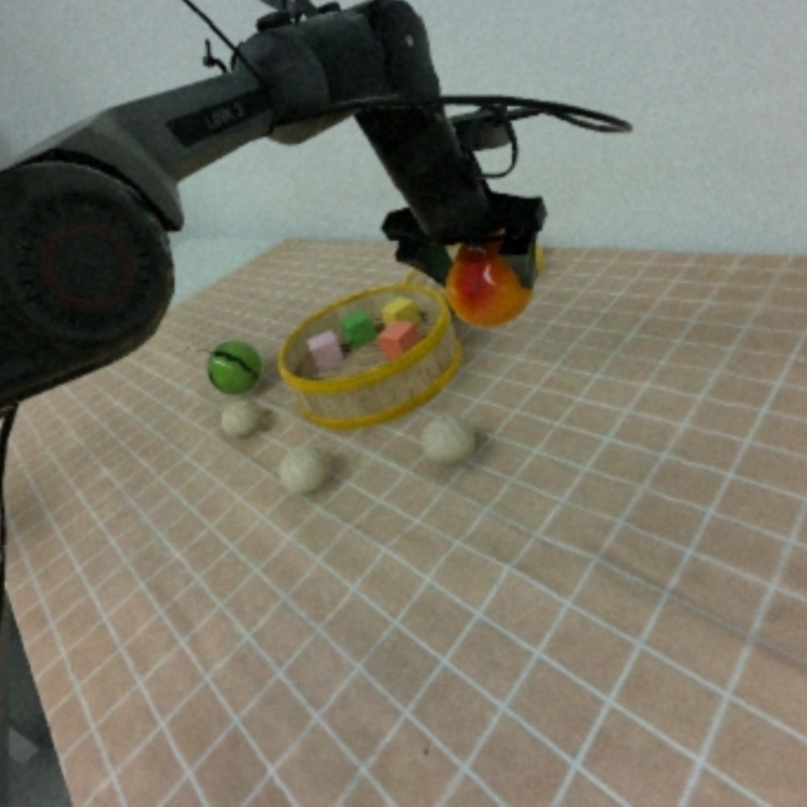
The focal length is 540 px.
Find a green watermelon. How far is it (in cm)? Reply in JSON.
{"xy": [237, 374], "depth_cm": 72.2}
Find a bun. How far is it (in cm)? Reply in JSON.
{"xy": [447, 430], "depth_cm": 50.0}
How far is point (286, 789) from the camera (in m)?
0.329
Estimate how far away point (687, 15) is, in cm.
56.4
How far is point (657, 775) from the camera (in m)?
0.278
